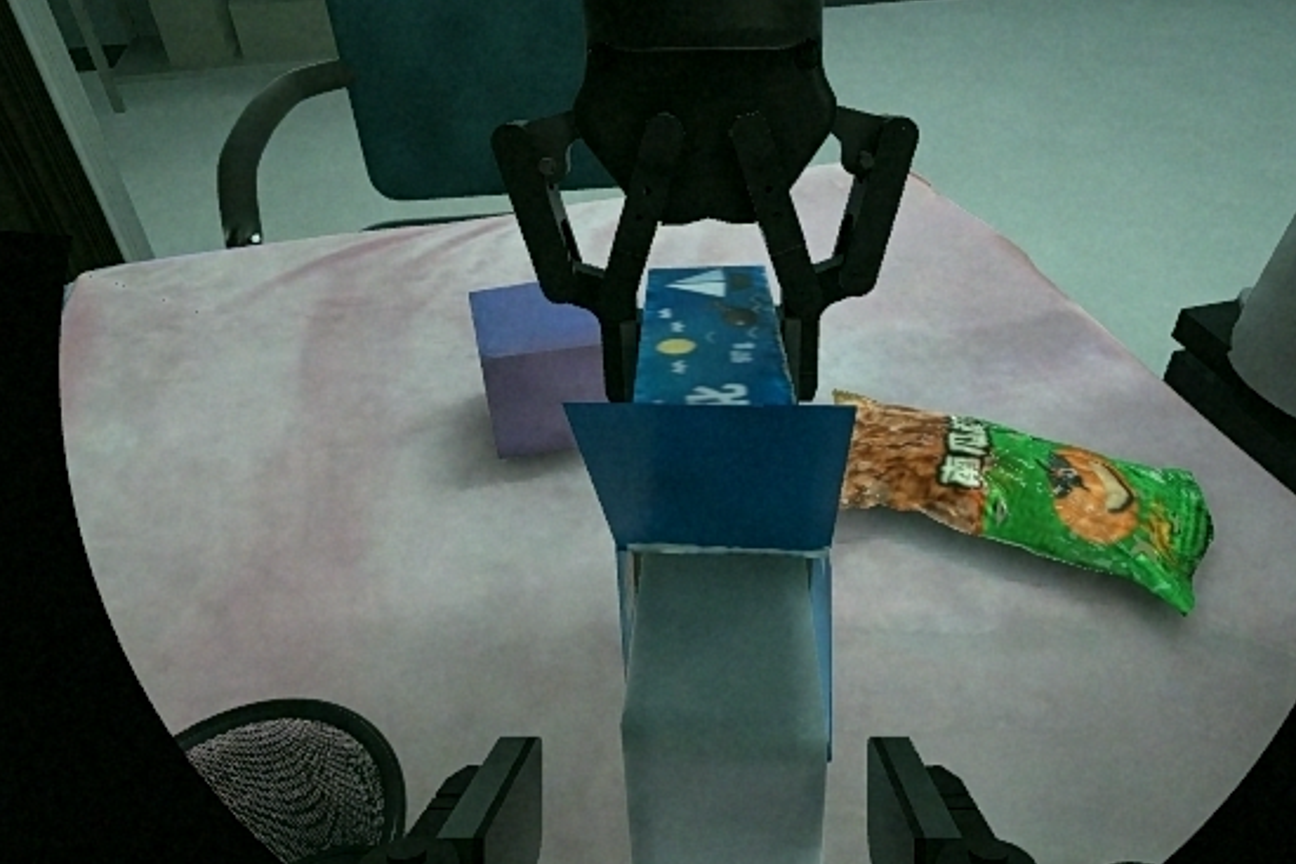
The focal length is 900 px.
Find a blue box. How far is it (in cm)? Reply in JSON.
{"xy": [729, 429], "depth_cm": 14.4}
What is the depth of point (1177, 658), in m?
0.407
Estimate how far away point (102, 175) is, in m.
1.181
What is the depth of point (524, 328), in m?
0.489
